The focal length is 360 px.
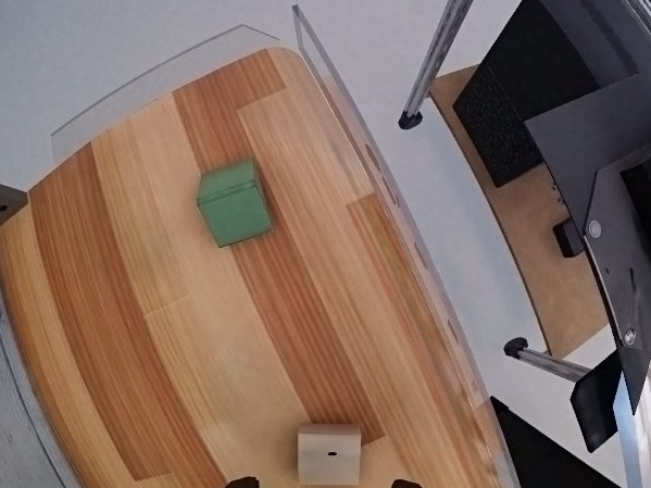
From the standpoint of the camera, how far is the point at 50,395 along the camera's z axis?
0.557 feet

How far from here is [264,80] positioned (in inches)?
7.30

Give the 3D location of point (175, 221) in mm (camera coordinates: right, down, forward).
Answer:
(-78, -12, 179)

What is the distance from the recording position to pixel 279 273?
0.575ft

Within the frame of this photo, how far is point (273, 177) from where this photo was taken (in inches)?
7.08

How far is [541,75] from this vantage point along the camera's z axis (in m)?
0.324

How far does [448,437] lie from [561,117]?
0.183 meters

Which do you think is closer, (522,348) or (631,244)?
(631,244)

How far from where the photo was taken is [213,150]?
0.597ft

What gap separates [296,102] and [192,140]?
0.059 metres

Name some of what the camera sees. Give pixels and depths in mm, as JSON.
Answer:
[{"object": "green block", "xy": [245, 212], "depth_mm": 167}, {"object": "natural wood block", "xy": [338, 446], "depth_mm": 153}]

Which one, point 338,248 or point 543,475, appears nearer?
point 338,248

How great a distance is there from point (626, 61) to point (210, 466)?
19.70 inches

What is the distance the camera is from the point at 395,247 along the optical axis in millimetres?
175

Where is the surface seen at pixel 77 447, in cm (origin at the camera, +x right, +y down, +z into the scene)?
(-15.5, 12.8, 16.6)

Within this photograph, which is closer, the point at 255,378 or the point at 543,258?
the point at 255,378

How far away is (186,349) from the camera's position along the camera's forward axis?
0.565 feet

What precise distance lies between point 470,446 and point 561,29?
1.204 ft
